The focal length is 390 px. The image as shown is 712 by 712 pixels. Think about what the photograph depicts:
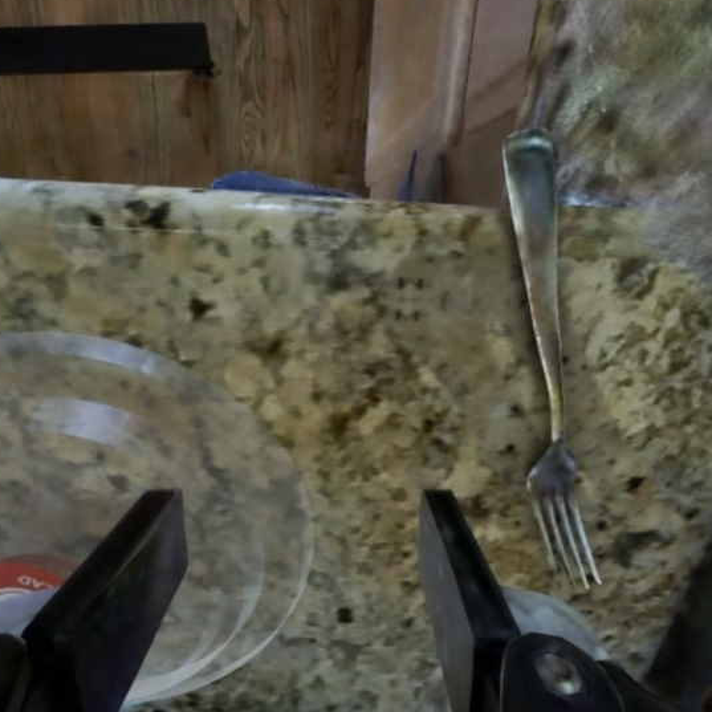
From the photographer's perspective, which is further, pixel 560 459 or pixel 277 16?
pixel 277 16

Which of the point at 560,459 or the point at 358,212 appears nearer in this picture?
the point at 358,212

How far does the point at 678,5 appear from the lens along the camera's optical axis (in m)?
0.135

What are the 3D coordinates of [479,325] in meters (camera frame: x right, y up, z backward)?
(0.052, 0.013, -0.168)

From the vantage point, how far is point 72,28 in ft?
2.479

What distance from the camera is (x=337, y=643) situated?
0.227m

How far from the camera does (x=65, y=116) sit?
2.851 ft

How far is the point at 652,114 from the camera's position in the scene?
0.480ft

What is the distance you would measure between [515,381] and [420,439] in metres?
0.050

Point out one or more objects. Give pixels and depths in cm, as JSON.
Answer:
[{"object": "cabinet door", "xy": [415, 66], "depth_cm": 46.6}]

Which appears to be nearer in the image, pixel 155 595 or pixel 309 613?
pixel 155 595

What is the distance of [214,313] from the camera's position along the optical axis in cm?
15.5

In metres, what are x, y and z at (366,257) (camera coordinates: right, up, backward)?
(0.004, 0.039, -0.154)

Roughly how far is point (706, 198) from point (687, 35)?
0.058m

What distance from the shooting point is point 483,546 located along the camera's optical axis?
212 millimetres

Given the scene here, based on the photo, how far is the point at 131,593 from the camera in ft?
0.211

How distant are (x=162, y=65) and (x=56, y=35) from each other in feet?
0.681

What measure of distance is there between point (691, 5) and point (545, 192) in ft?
0.240
